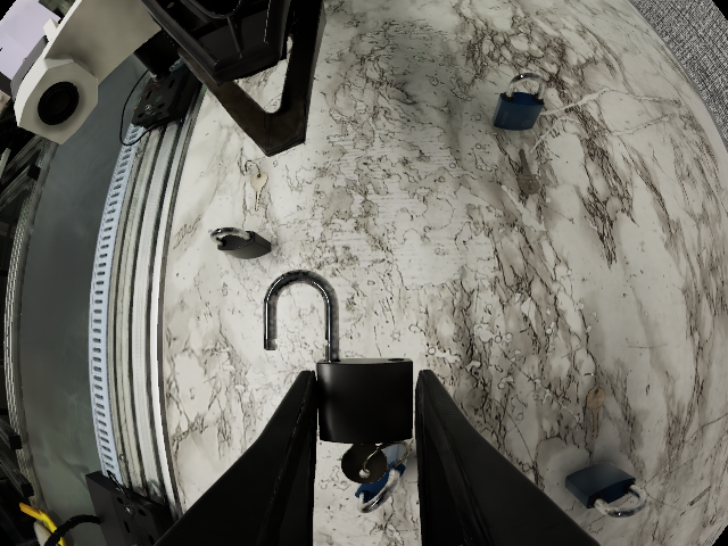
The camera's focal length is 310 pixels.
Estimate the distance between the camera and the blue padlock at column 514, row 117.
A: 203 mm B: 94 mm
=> A
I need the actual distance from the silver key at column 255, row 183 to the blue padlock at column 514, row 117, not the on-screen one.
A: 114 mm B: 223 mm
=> B
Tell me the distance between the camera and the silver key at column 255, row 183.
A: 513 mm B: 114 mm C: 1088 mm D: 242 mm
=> D
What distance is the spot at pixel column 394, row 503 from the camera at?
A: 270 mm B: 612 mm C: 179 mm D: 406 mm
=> C
